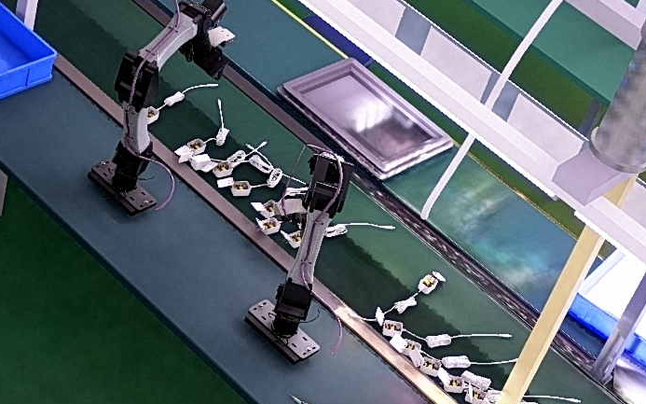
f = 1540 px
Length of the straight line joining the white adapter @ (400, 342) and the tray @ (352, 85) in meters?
1.07
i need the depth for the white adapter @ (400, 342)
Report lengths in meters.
3.95
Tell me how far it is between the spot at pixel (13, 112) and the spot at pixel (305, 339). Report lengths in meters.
1.09
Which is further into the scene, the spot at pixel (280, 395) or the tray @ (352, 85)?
tray @ (352, 85)
